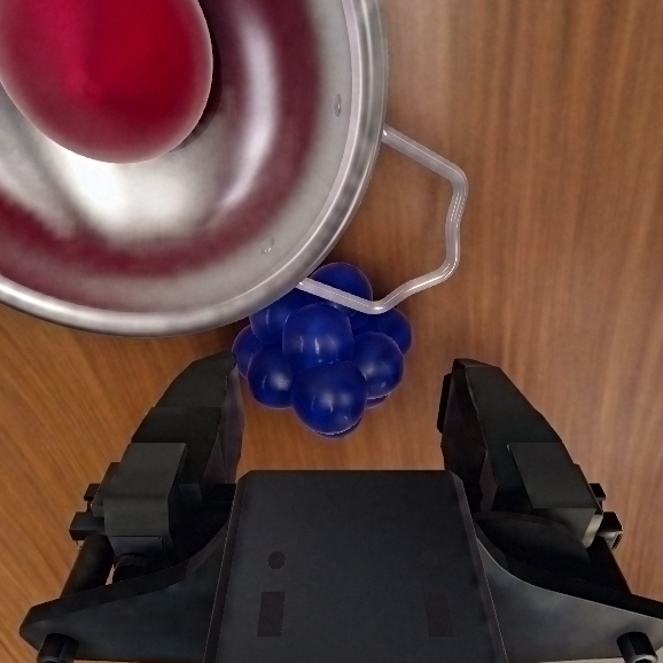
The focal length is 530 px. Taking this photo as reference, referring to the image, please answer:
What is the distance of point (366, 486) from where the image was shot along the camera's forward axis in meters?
0.06

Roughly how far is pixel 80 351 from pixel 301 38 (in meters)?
0.10

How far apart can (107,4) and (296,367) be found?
0.08 meters

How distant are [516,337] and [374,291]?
1.80 inches

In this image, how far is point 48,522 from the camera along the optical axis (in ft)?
0.65

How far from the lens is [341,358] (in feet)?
0.42

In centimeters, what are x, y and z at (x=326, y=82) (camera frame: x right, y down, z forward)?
(-0.1, -4.8, 10.4)

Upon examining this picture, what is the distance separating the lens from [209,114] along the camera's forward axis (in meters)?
0.12

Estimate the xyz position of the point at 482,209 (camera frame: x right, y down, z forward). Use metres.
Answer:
(0.038, -0.031, 0.134)

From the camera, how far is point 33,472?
0.18 m

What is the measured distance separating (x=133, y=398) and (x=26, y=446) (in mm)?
44

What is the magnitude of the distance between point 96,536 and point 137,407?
0.08 meters

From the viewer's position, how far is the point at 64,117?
0.09 m

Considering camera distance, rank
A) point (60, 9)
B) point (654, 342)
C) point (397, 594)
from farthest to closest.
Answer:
1. point (654, 342)
2. point (60, 9)
3. point (397, 594)

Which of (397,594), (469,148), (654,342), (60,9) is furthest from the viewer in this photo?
(654,342)

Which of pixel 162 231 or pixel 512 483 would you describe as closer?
pixel 512 483

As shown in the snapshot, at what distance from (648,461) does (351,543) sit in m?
0.17

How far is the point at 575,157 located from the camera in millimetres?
128

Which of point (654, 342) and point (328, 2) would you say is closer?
point (328, 2)

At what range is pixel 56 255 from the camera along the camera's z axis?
0.392ft

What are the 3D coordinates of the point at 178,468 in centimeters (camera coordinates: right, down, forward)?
(-2.7, 2.4, 9.3)

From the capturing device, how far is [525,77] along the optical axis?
0.12m

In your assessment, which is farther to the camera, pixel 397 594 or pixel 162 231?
pixel 162 231
